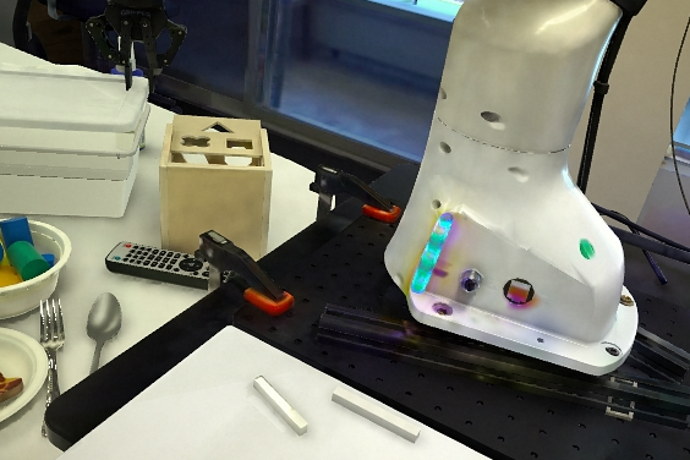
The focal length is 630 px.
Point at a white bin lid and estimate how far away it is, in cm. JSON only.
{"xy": [6, 85], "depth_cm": 89.6}
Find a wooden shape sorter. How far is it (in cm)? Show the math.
Pixel: (201, 195)
Endpoints: (159, 183), (271, 191)
Size in the image = √((271 − 159)² + (191 − 183)²) = 112 px
Actual size ≈ 14.0 cm
Depth = focal length × actual size ÷ size in the image = 630 × 14.0 ÷ 112 = 78.8 cm
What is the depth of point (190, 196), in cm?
81.4
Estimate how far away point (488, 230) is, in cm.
47.3
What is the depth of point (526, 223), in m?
0.470
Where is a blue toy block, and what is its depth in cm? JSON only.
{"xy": [21, 229], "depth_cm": 75.4}
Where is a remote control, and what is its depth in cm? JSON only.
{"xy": [131, 259], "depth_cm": 80.8}
